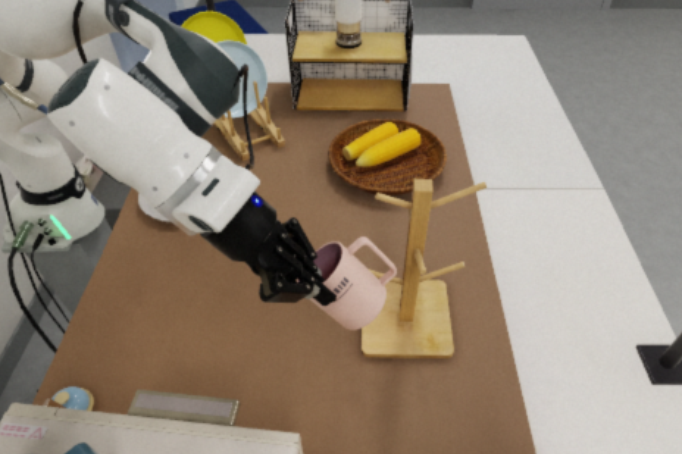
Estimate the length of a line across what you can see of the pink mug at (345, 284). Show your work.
True size ≈ 10.5 cm
Edges: (324, 311), (376, 247)
Size in the image = √((376 - 324)² + (311 - 247)²) = 82 px
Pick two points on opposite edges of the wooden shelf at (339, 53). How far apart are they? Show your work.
True size ≈ 32.6 cm
Edges: (288, 53), (412, 53)
Size in the image = 412 - 288 = 124 px
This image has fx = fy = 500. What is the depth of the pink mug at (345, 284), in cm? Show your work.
Distance = focal length · true size / size in the image = 500 · 10.5 / 82 = 64.0 cm
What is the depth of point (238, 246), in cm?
52.4
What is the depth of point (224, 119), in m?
1.255
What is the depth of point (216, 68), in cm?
53.7
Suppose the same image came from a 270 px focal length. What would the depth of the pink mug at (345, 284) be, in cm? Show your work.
Distance = focal length · true size / size in the image = 270 · 10.5 / 82 = 34.6 cm
